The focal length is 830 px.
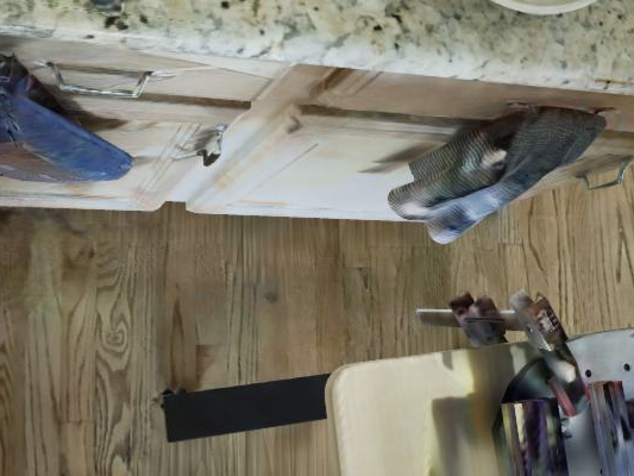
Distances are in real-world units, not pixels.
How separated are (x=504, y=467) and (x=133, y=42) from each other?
42.9 cm

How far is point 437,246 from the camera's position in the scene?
1660 mm

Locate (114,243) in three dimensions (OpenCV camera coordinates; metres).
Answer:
(-0.354, 0.009, 1.445)

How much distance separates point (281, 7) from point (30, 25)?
0.584 ft

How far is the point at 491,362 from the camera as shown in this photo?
67.9 cm

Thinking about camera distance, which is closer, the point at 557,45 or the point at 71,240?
the point at 557,45

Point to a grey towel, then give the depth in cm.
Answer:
(470, 170), 88.2 cm

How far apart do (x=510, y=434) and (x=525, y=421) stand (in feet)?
0.050

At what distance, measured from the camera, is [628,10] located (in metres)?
0.724

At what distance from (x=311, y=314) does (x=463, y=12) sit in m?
0.950

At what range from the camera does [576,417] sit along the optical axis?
2.238ft

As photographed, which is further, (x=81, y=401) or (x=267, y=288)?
(x=267, y=288)

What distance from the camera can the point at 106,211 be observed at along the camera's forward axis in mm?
1448

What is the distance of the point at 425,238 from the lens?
165.3 centimetres

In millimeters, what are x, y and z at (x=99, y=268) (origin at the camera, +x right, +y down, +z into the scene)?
(-377, 53, 1430)

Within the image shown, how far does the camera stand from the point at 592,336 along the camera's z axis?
700 mm

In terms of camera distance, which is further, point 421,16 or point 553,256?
point 553,256

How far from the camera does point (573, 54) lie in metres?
0.697
